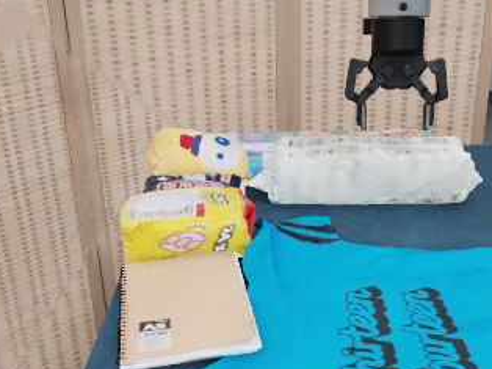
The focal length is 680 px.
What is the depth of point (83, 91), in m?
1.396
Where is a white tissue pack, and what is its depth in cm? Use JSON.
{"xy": [354, 182], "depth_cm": 106.9}
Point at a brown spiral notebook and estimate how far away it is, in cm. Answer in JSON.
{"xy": [195, 324], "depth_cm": 76.5}
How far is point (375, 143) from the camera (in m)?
1.105
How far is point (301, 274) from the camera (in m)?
0.882
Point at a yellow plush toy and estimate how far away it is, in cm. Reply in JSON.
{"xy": [188, 149], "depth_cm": 106.9}
